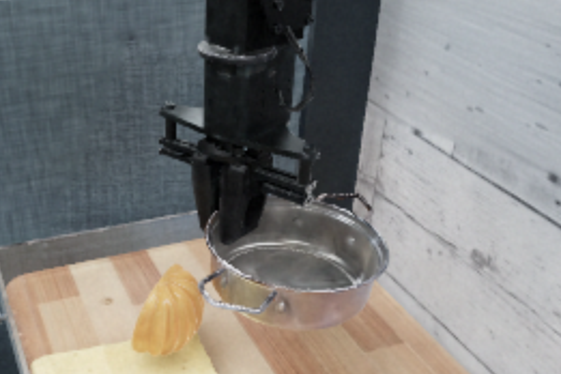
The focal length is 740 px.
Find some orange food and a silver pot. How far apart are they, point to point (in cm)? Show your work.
Orange food: pixel (162, 325), depth ~ 41.4 cm
Silver pot: pixel (280, 259), depth ~ 42.7 cm
Difference across the image ~ 7.8 cm
Depth difference = 42.7 - 41.4 = 1.3 cm
Total distance = sqrt(difference across the image**2 + depth difference**2) = sqrt(7.8**2 + 1.3**2) = 7.9 cm
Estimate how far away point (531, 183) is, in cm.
36.0
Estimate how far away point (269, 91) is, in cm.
37.8
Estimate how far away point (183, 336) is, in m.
0.426
